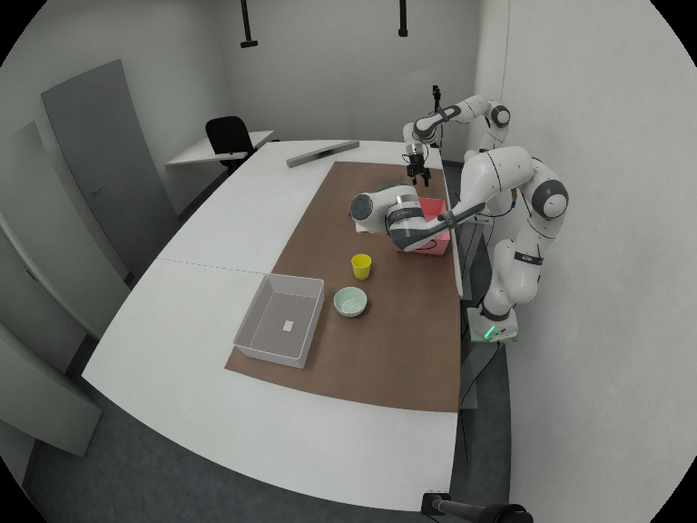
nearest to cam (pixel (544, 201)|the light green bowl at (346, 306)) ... pixel (544, 201)
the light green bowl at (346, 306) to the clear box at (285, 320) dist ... 23 centimeters
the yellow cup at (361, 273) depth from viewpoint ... 108 centimeters
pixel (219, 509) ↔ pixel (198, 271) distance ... 134 centimeters
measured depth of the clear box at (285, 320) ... 99 centimeters
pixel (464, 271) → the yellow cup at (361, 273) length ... 111 centimeters
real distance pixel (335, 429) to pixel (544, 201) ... 83 centimeters
